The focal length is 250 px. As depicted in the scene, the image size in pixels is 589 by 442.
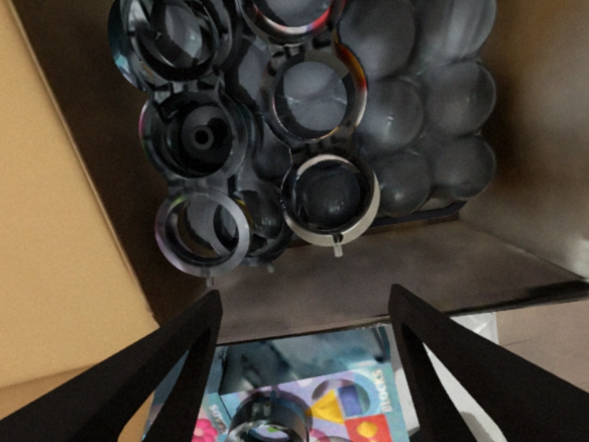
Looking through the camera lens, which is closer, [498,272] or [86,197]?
[86,197]

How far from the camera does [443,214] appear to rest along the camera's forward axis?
0.723 feet

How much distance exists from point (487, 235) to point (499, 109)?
0.103 m

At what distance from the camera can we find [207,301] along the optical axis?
9.9 cm

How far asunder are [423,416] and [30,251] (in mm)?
199

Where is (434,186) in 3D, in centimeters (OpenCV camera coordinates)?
(9.2, -2.4, 16.8)

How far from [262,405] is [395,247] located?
166 mm

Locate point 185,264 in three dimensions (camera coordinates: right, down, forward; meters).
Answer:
(-0.070, 0.027, 0.163)

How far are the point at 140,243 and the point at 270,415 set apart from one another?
5.82 inches

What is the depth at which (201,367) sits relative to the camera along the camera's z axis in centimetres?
9.5

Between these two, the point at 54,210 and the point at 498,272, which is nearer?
the point at 54,210

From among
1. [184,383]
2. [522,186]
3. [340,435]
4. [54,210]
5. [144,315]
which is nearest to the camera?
[184,383]

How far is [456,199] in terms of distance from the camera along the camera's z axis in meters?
0.170

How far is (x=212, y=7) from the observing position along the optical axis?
14.0 centimetres

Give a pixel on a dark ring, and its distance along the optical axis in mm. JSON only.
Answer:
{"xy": [304, 420], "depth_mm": 199}

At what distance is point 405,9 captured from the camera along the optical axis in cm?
13.8

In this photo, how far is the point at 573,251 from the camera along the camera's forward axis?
0.157 metres

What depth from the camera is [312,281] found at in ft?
0.681
